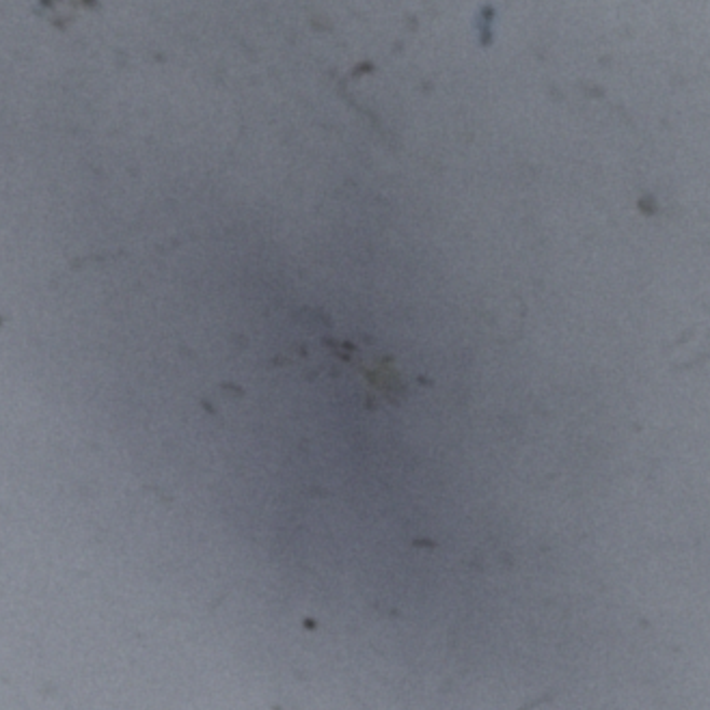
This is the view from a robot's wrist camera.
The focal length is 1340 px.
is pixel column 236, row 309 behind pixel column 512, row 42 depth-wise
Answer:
yes
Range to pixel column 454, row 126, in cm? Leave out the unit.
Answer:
16.5
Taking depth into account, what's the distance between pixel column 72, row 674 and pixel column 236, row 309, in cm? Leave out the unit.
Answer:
8.8
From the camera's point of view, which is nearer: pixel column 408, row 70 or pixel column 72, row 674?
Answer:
pixel column 408, row 70
